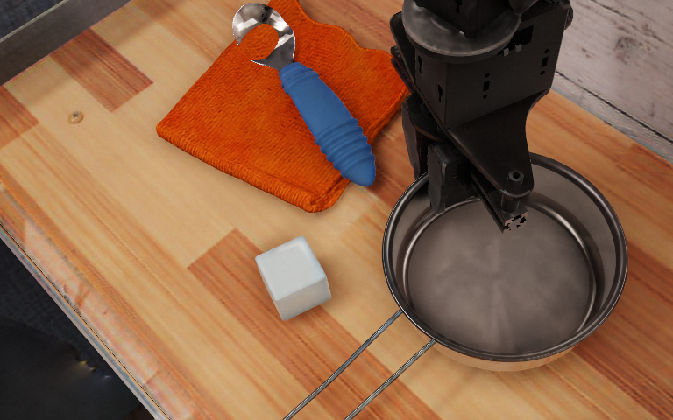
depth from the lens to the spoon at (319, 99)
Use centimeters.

37.9 centimetres from the camera.

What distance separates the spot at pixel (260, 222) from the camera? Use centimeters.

36.9 centimetres from the camera.

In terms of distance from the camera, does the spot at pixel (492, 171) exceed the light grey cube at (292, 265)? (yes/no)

No.

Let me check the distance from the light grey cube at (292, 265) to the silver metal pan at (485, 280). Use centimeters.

Roughly 8.6 centimetres in a straight line.

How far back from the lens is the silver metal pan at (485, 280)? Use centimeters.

Approximately 33.2 centimetres.

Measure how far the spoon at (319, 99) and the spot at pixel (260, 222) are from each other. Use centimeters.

About 6.9 centimetres.

